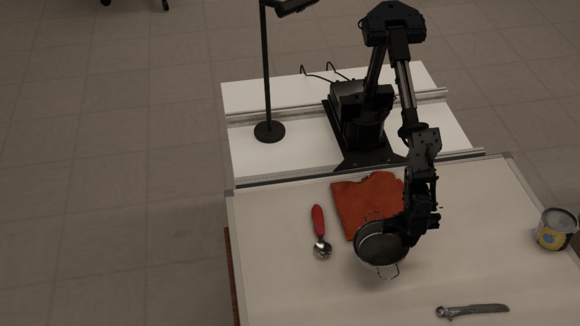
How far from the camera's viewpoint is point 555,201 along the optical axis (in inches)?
83.75

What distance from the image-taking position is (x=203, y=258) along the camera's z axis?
197.0 centimetres

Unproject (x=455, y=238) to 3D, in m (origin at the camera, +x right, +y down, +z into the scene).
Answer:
(0.317, 0.145, 1.087)

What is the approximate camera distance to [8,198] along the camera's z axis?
219.6 centimetres

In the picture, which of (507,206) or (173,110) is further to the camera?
(173,110)

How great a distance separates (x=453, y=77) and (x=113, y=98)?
161.2 centimetres

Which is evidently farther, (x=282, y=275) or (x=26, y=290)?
(x=26, y=290)

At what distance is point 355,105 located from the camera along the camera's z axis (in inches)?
46.35

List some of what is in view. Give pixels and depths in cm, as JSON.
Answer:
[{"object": "silver metal pot", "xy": [373, 244], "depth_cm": 102.3}, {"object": "red handled utensil", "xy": [319, 223], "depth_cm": 110.5}, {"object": "grey knife", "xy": [478, 308], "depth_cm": 97.3}]

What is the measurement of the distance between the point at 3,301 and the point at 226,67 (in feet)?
4.822

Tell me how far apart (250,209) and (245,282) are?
0.576ft

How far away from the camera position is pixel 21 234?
2.068 metres

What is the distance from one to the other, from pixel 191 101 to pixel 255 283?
1716 millimetres

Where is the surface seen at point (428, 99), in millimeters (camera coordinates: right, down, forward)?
(351, -161, 1437)

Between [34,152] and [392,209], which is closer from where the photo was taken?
[392,209]

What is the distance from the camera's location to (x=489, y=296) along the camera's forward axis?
994 mm

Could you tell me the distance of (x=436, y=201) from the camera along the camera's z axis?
1.157 m

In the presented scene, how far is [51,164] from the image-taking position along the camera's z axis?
2332 millimetres
